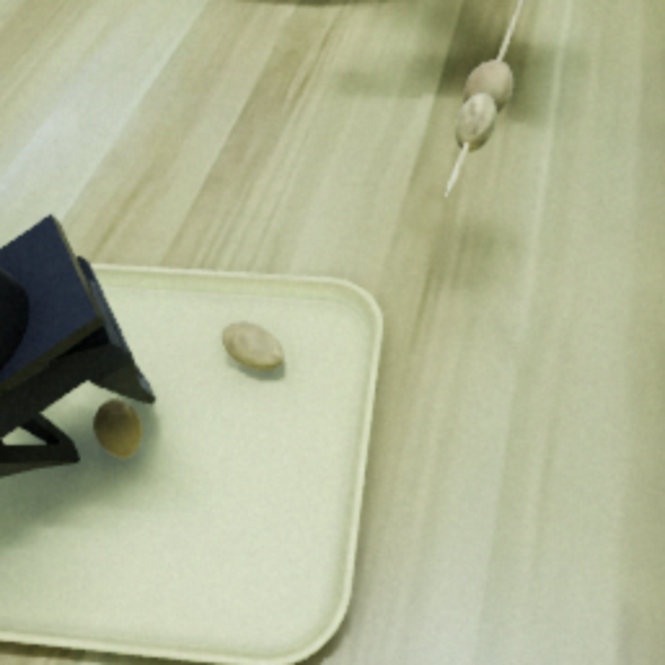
- range to the spot at column 3, row 588: 13.7 in.
- camera distance difference the spot at column 417, row 441 vs the spot at column 335, row 599: 2.2 in.
- range to the spot at column 479, row 50: 23.5 in.
- distance from camera to the spot at column 249, row 58: 24.0 in.
- the spot at column 112, row 107 depth (from camera): 22.8 in.
- the spot at column 298, row 247 depth from viewpoint: 18.7 in.
- range the spot at column 479, row 50 to the spot at column 112, row 107: 11.5 in.
